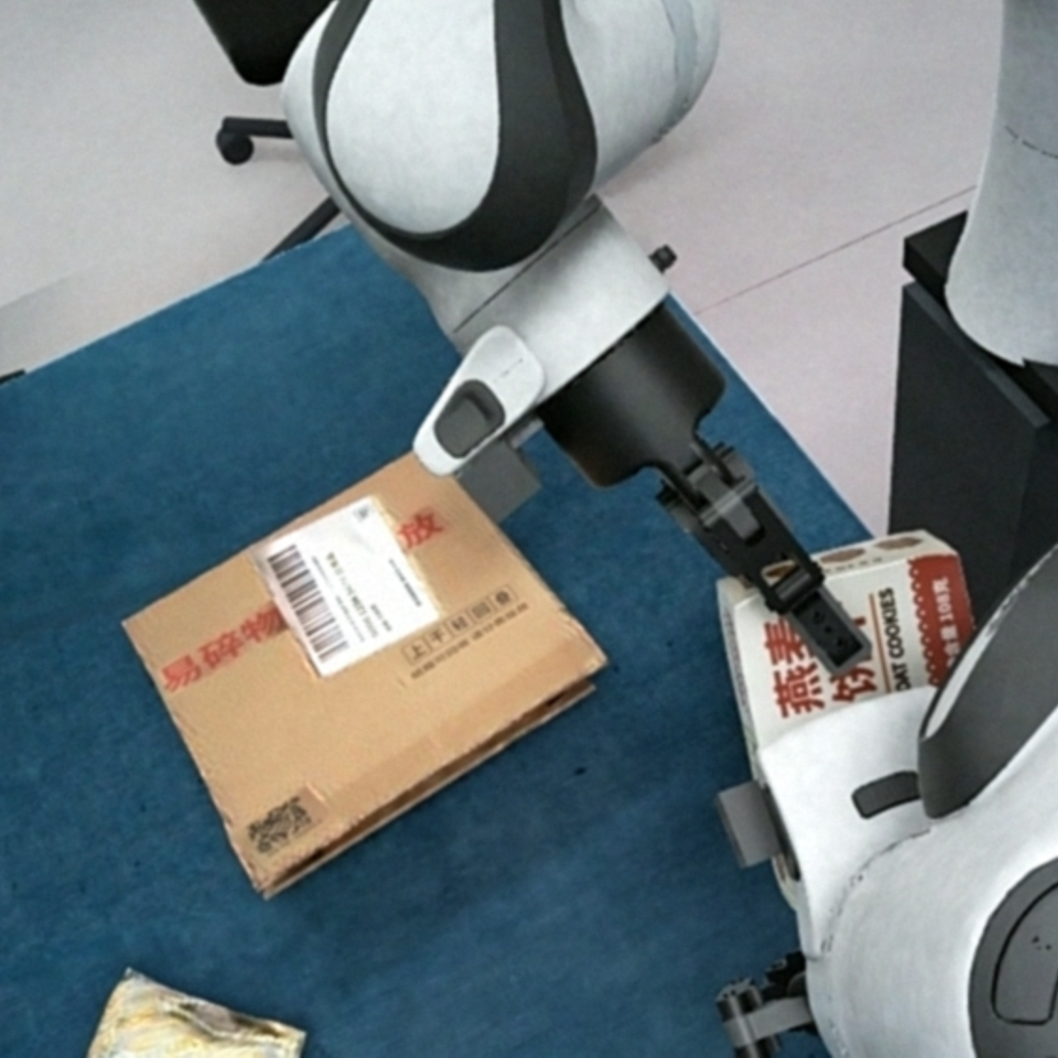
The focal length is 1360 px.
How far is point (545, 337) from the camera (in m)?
0.549
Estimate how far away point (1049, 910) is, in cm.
26.5
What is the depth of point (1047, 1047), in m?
0.261
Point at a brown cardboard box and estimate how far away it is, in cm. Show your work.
Location: (410, 651)
Edges: (195, 760), (520, 553)
Span in the image = √((520 − 195)² + (760 − 553)²) = 385 px
True span ≈ 19.9 cm
Distance = focal length × true span / span in the image = 1360 × 19.9 / 385 = 70.3 cm
